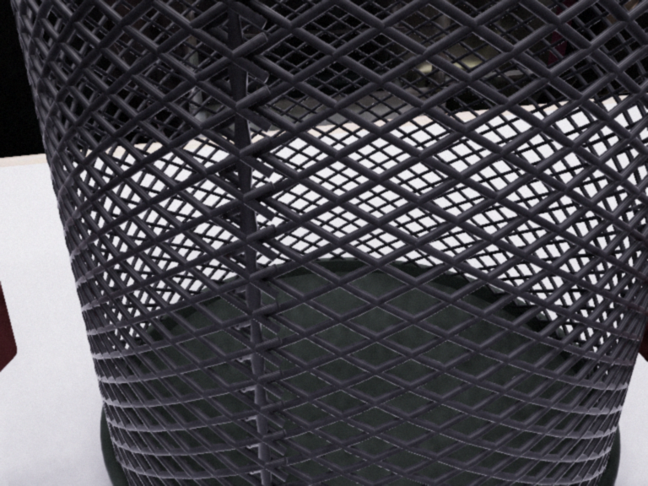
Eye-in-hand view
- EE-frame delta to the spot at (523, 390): 3 cm to the right, 2 cm down, 1 cm forward
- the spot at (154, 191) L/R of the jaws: left
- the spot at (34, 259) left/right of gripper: left
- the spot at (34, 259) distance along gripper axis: 7 cm
